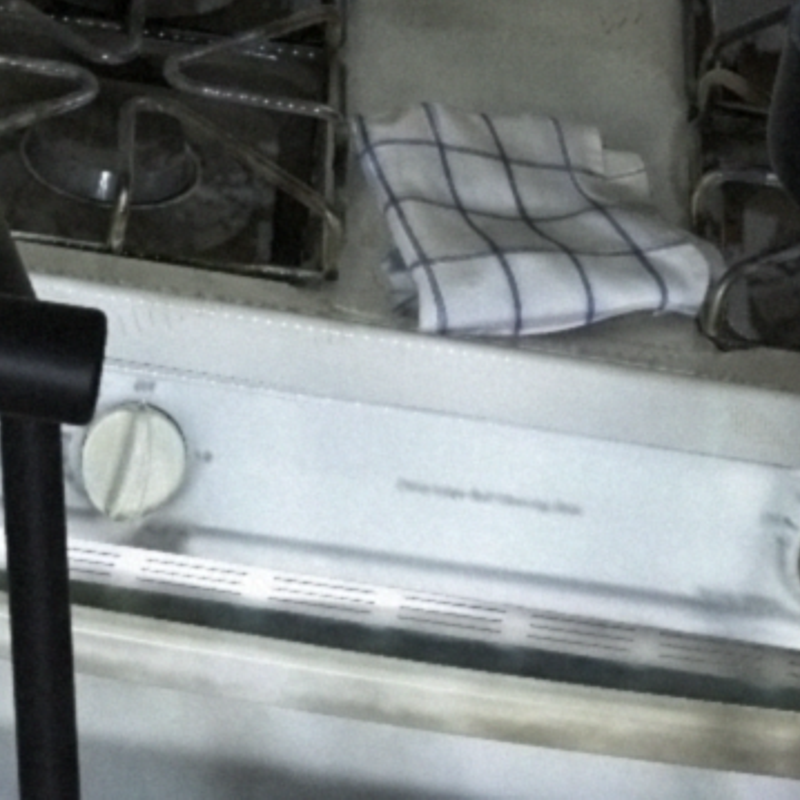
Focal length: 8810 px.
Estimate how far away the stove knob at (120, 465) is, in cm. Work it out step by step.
Real span ≈ 5.2 cm
Edge pixels: (85, 483), (182, 435)
Span in pixels = √((182 − 85)² + (483 − 435)²) = 108 px
Depth = focal length × real span ÷ span in pixels = 8810 × 5.2 ÷ 108 = 424.2 cm
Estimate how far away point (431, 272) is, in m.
4.141
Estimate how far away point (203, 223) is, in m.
4.246
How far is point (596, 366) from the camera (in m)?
4.124
